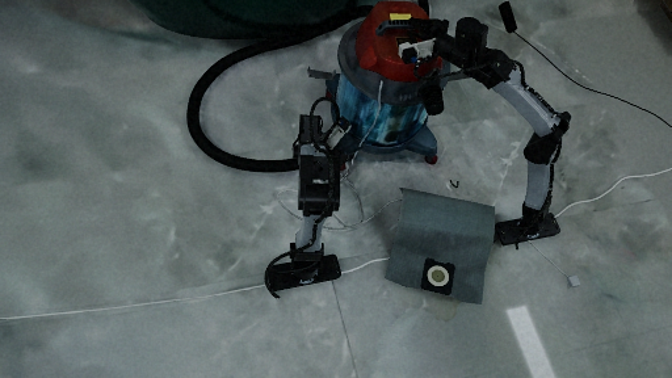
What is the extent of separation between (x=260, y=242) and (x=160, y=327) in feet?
1.16

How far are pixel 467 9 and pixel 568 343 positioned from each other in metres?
1.29

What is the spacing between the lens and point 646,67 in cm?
230.9

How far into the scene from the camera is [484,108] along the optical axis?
2102 millimetres

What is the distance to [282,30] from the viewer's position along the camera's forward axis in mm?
2065

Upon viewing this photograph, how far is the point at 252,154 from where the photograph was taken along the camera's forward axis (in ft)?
6.18

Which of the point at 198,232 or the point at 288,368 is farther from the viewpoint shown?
the point at 198,232

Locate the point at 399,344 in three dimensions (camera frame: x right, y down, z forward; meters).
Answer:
(0.171, 0.419, 1.648)

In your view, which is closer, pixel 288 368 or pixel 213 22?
pixel 288 368

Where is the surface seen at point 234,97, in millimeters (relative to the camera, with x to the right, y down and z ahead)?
(-329, -295, 1981)

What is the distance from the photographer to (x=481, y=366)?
64.86 inches

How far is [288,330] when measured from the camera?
5.336ft

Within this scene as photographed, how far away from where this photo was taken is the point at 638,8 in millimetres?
2474

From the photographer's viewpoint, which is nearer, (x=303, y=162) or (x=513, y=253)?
(x=303, y=162)

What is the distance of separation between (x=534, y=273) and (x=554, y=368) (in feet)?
0.91

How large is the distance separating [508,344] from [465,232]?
328 mm

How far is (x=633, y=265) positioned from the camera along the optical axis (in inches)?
73.58
